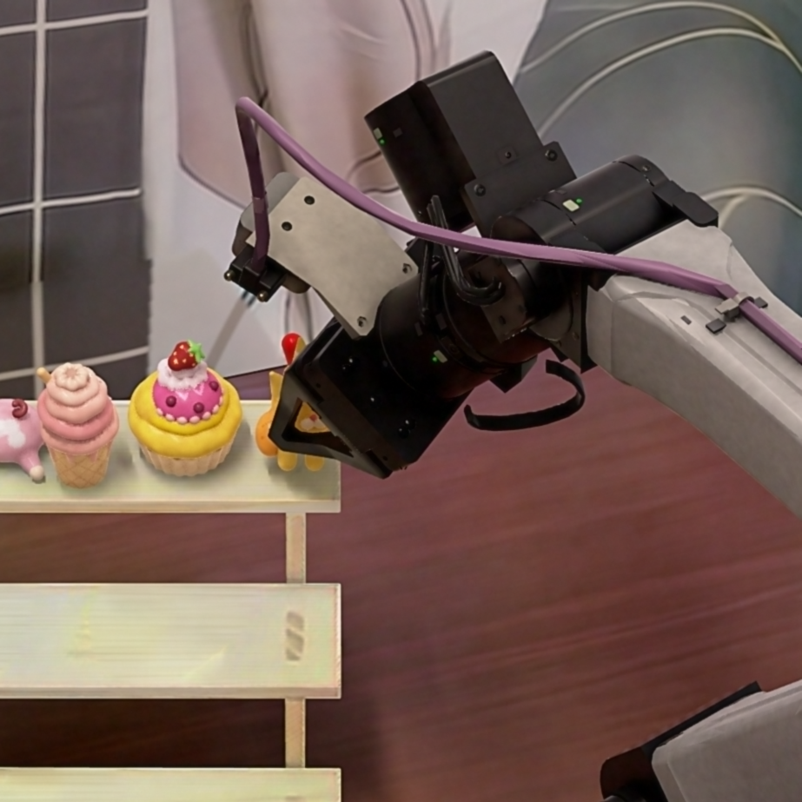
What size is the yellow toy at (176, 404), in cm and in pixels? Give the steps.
Real size ≈ 5.4 cm
Endpoints: (152, 373), (220, 463)
Size in the image = √((220 - 152)² + (463 - 373)²) = 113 px
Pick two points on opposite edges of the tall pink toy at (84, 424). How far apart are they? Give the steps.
Real size ≈ 3.8 cm
Endpoints: (40, 431), (118, 419)
Size in the image = √((118 - 40)² + (431 - 419)²) = 79 px
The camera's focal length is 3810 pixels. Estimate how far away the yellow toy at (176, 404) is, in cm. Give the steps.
Depth = focal length · real size / size in the image = 3810 · 5.4 / 113 = 182.1 cm
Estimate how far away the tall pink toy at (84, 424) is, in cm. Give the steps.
Depth = focal length · real size / size in the image = 3810 · 3.8 / 79 = 183.3 cm
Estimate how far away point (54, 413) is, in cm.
179.2
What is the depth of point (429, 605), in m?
2.00
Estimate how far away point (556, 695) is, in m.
1.95
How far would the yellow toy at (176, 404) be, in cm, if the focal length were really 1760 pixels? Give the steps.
Depth = focal length · real size / size in the image = 1760 · 5.4 / 113 = 84.1 cm
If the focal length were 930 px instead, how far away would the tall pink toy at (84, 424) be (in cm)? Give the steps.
Depth = focal length · real size / size in the image = 930 · 3.8 / 79 = 44.7 cm
